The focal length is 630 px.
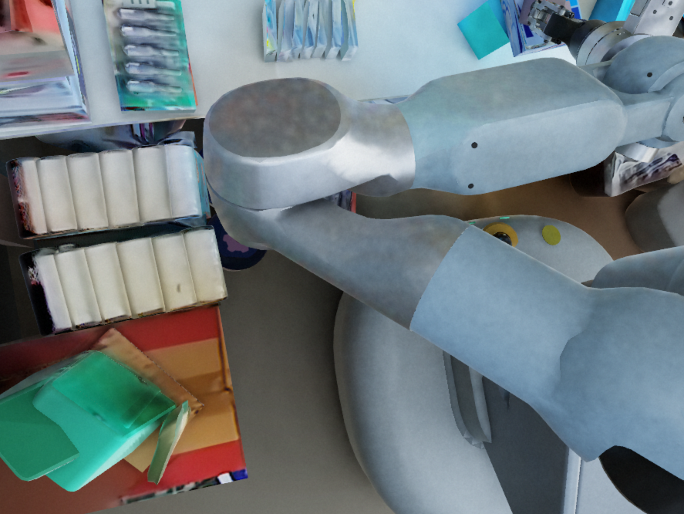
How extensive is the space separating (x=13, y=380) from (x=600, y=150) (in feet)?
2.261

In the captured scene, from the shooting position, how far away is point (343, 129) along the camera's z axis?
17.64 inches

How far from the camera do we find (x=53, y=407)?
2.118 feet

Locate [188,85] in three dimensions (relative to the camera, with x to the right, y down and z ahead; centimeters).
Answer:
(-19.8, -22.2, 82.6)

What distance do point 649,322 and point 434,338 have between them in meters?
0.135

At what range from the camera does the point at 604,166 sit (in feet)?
4.045

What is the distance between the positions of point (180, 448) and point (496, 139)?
556 mm

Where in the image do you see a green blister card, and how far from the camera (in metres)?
(139, 54), 0.806 metres

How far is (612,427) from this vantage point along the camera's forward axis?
14.41 inches

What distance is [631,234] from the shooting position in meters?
1.419

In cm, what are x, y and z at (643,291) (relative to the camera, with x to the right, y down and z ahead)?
(18.9, 2.1, 39.2)

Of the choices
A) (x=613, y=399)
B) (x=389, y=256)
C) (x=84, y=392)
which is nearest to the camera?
(x=613, y=399)

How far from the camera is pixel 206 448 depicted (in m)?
0.805

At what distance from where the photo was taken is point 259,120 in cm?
44.6

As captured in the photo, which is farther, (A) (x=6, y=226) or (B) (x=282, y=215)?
(A) (x=6, y=226)

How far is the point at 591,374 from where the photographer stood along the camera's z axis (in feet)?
1.201

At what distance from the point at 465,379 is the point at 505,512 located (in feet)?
0.852

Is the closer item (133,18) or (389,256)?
(389,256)
